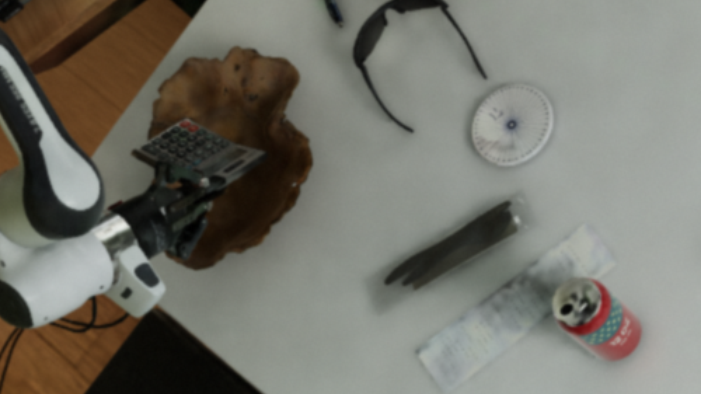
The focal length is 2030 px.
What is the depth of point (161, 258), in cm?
265.3
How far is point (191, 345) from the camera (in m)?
2.846
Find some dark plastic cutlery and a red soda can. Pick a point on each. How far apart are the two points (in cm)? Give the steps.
Dark plastic cutlery: at (440, 253), depth ≈ 241.7 cm
Red soda can: at (592, 303), depth ≈ 218.1 cm
Difference in the image plane ≈ 15.1 cm
Depth difference = 241.7 - 218.1 = 23.6 cm
Total distance = √(difference in the image plane² + depth difference²) = √(15.1² + 23.6²) = 28.0 cm
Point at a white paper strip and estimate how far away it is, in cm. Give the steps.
Pixel: (539, 282)
Edge pixels: (430, 372), (602, 243)
Apparent span = √((602 - 430)² + (372 - 243)²) = 215 px
Actual span ≈ 25.1 cm
Depth = focal length × actual span / apparent span = 2030 × 25.1 / 215 = 237.0 cm
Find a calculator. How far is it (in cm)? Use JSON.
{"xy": [199, 143], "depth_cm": 258.4}
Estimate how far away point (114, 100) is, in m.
3.752
